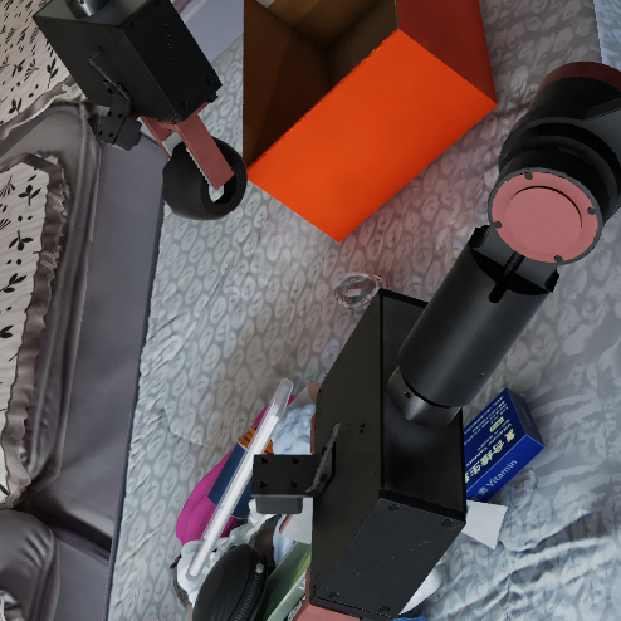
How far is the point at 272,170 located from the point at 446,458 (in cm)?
63.2

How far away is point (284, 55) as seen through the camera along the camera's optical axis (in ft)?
5.48

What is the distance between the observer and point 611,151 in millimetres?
816

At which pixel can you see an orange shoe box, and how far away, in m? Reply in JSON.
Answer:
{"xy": [414, 73], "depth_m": 1.418}

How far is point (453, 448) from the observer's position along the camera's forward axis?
2.904 ft

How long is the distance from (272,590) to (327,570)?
15.95 inches

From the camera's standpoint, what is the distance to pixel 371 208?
1503 mm

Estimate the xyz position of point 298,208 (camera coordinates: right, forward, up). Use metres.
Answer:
(-0.010, 1.501, 0.084)

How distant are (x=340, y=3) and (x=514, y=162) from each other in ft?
3.05

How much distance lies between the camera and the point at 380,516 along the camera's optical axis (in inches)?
33.62

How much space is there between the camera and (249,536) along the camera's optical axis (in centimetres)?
129.3

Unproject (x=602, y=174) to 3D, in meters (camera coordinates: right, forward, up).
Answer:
(0.128, 0.812, 0.060)

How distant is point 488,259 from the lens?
826 mm

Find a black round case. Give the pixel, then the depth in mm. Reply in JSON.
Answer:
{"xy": [230, 586], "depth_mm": 1249}

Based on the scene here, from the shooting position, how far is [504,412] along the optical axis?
1190mm

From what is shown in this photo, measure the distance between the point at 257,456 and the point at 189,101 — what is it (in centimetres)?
42.9
